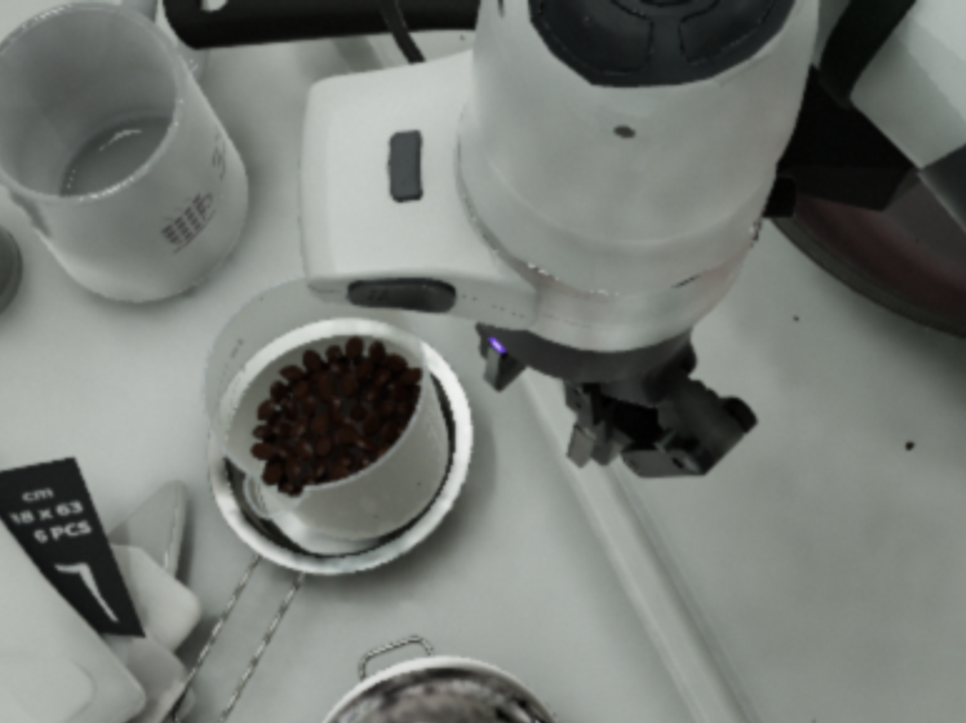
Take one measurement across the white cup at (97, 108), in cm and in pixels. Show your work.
Real size ≈ 12.1 cm
Edges: (29, 20), (217, 265)
Apparent size = √((217 - 29)² + (265 - 20)²) = 309 px
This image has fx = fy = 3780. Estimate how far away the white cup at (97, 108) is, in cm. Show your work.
Depth = focal length × real size / apparent size = 3780 × 12.1 / 309 = 148.0 cm
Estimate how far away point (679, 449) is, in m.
1.161
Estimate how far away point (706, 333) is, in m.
1.410
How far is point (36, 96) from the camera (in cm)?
143.7
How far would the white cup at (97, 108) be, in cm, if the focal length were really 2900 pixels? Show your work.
Depth = focal length × real size / apparent size = 2900 × 12.1 / 309 = 113.6 cm
